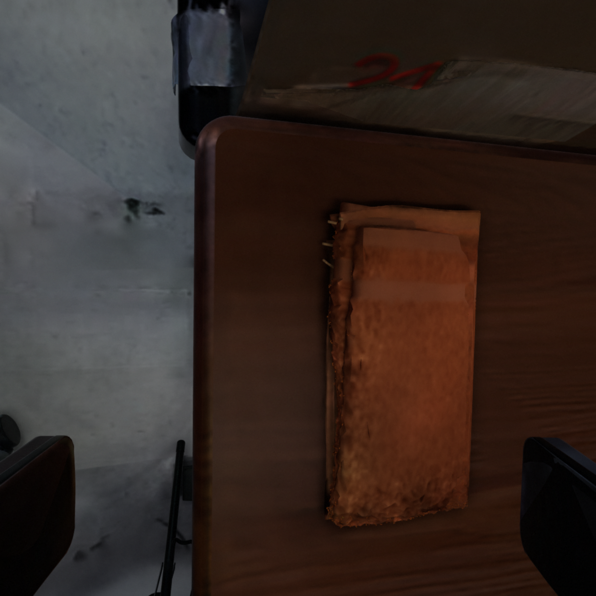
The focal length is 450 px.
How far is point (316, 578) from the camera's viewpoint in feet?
0.806

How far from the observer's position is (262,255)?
8.93 inches

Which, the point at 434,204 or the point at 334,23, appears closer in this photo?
the point at 334,23

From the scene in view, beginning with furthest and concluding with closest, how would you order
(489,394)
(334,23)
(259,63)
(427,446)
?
(489,394)
(427,446)
(259,63)
(334,23)

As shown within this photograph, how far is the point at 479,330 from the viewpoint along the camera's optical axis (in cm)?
26.3

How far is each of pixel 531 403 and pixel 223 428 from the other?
0.186m

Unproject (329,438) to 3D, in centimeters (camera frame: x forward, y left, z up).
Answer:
(23.9, -1.7, -7.4)

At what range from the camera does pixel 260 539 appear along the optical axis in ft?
0.774

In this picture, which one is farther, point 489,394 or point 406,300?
point 489,394

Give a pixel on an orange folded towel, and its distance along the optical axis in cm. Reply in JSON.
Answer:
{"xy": [373, 336], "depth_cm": 22.7}

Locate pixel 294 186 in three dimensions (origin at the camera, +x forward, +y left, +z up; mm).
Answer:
(229, 2, 56)

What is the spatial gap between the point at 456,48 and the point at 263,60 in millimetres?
91

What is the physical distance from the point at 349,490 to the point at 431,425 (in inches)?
2.16

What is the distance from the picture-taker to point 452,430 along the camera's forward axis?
248 millimetres

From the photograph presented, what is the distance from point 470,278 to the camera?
0.247m

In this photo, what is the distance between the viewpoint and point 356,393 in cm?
22.6

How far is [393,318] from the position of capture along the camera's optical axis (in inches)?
9.01

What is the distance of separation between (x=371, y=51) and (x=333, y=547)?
0.254 meters
